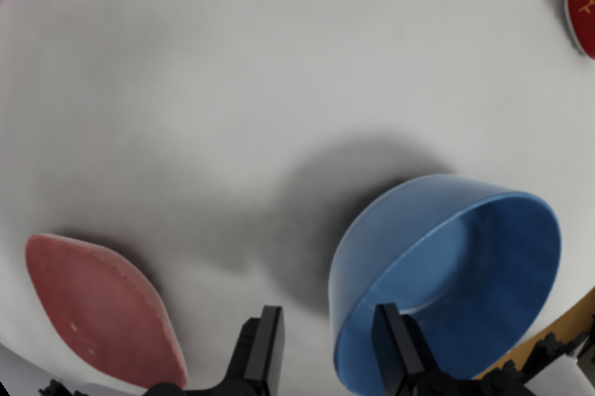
Find the offset of the spot at pixel <146, 193> from the fingertip point, expressed in the gripper frame. No need to be exact.
Answer: 4 inches left, 2 inches up and 2 inches forward in the gripper frame.
what's the side-to-side gap from the fingers to the spot at pixel <386, 135>
No need to be exact.
Answer: It comes to 1 inch right.
whats the distance gripper tips -> the spot at pixel <204, 369>
No need to be exact.
Answer: Roughly 6 inches.
Camera frame question: should the TCP go up or down to point at the spot at pixel <386, 135>?
Answer: It has to go up to point at the spot at pixel <386, 135>.
How far in front of the end effector tip, along its axis, is the spot at pixel <386, 135>? No need to be exact.
Answer: 2 inches more.
